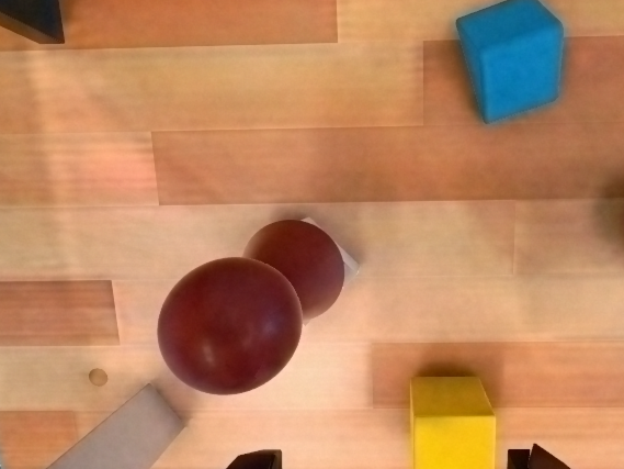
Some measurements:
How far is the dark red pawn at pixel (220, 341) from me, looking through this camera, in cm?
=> 8 centimetres.
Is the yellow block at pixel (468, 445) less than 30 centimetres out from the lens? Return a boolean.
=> True
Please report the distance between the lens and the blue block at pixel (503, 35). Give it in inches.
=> 5 inches.
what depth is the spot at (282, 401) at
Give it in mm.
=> 174 millimetres.
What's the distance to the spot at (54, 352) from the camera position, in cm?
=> 19 centimetres.
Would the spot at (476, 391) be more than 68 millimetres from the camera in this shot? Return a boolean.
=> True
